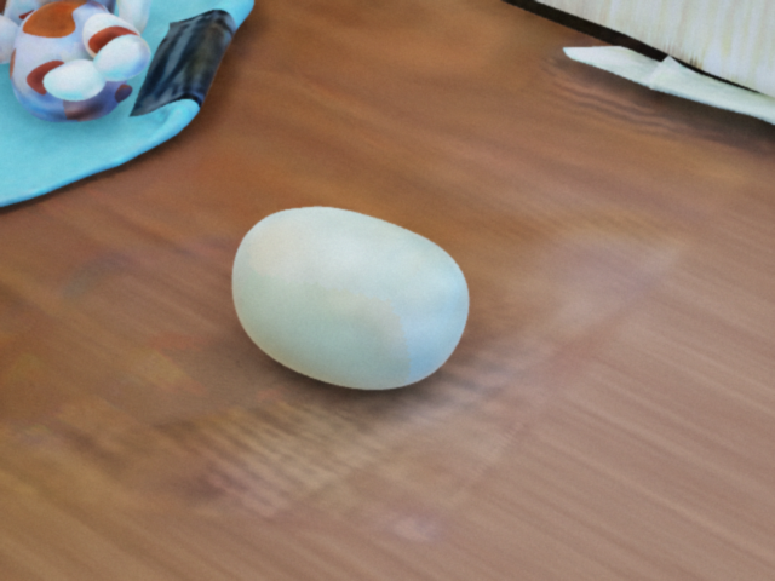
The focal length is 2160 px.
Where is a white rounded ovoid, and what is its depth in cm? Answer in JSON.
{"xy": [320, 314], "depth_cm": 47.5}
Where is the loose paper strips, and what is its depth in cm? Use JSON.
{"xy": [747, 104], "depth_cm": 58.6}
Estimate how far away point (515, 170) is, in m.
0.57
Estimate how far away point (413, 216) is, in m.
0.55
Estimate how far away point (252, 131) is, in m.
0.59
